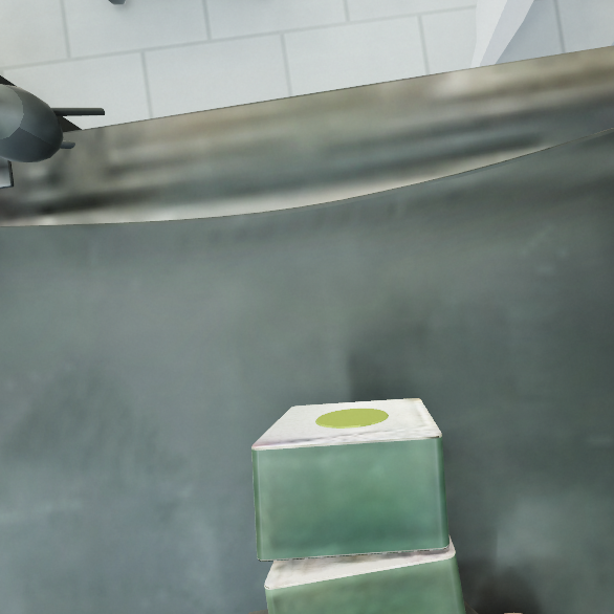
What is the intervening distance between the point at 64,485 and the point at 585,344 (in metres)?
0.19

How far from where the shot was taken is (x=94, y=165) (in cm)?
15.3

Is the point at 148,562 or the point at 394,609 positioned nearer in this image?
the point at 394,609

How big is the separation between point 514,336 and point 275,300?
8.8cm

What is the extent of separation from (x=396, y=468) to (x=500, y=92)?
0.14 metres

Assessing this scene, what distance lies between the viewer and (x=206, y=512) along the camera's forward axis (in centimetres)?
13.8

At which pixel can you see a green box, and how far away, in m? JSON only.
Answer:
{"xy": [357, 469], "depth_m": 0.067}

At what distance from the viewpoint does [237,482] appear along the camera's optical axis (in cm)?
13.7

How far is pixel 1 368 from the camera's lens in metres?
0.15

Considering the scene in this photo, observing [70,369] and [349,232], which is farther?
[70,369]

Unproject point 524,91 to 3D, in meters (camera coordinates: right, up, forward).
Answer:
(0.083, 0.080, 0.122)

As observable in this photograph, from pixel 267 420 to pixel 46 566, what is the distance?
0.304 ft

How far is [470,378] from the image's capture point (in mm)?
121

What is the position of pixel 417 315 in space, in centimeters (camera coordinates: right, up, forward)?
(4.3, -0.3, 12.6)

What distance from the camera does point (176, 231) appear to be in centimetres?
14.1

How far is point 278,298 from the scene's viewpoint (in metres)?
0.14

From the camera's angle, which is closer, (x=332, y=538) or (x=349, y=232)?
(x=332, y=538)

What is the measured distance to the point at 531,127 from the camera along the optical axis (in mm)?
120
